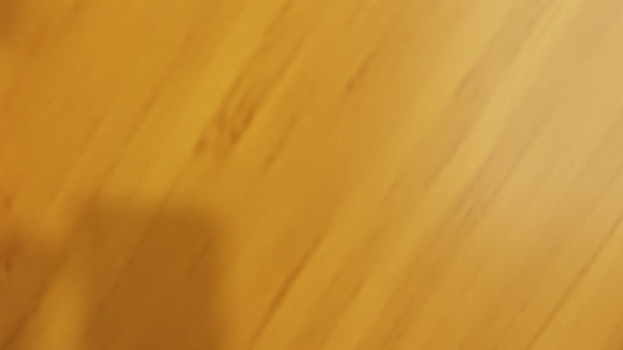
lens-to-spot at pixel 336,122 distance - 136mm
lens-to-spot at pixel 257,315 distance - 142mm
viewer distance to the spot at pixel 446,302 - 145mm
depth of the spot at pixel 149,306 - 140mm
the spot at pixel 522,342 camera distance - 148mm
est. distance the spot at pixel 257,315 to the spot at pixel 522,342 - 49mm
lens-to-spot at pixel 72,155 distance - 133mm
measured depth of the spot at pixel 380,330 - 145mm
